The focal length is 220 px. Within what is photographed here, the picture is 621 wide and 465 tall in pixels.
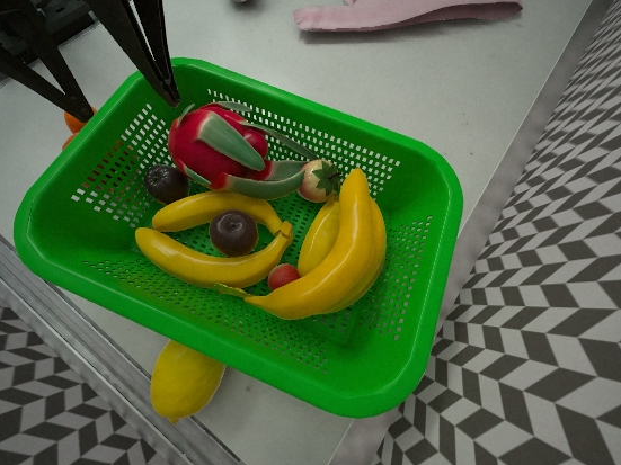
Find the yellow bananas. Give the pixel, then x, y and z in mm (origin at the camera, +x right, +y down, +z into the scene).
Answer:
(307, 298), at (-4, 56, 179)

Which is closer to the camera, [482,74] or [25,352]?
[25,352]

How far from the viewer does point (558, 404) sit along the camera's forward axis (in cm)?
14.3

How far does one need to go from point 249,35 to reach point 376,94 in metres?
0.26

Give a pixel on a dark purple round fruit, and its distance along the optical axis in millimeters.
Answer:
(230,230), 231 millimeters

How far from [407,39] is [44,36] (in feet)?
1.71

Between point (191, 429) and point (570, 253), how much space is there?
1.393 ft

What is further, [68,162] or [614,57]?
[614,57]

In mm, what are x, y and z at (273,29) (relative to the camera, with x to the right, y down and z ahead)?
(-71, -372, 425)

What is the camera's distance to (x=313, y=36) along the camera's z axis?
0.43 m

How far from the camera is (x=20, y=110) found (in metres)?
0.33

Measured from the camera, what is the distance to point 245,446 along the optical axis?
8.69 inches

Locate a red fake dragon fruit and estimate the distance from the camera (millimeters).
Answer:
(207, 155), 229 millimeters

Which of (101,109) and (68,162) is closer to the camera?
(68,162)

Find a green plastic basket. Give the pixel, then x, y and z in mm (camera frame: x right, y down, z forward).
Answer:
(352, 386), at (32, 122, 168)

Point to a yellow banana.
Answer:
[231, 270]

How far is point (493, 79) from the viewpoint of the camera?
0.43 meters

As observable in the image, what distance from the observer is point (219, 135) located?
0.731 ft

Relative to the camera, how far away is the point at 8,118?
0.32m

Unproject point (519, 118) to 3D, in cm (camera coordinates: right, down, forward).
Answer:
(35.5, -19.2, 40.0)

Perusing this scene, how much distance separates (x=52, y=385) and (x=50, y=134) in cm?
34.3

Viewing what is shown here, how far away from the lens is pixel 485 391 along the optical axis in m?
0.19
